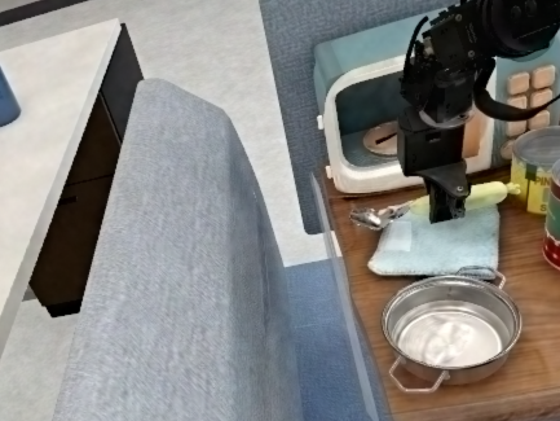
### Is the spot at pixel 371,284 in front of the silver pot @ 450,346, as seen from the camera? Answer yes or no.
no

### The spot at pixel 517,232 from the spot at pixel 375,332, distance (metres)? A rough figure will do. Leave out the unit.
0.18

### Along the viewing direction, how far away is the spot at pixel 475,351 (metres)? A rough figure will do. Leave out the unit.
0.50

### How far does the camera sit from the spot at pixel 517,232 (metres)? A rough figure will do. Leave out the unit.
0.61

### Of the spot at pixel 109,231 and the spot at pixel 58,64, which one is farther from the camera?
spot at pixel 58,64

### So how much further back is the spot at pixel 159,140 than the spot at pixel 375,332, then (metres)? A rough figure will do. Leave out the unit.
0.15

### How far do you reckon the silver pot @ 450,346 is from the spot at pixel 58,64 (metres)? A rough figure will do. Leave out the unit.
1.18

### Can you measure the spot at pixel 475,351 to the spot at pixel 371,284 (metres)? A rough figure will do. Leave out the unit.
0.12

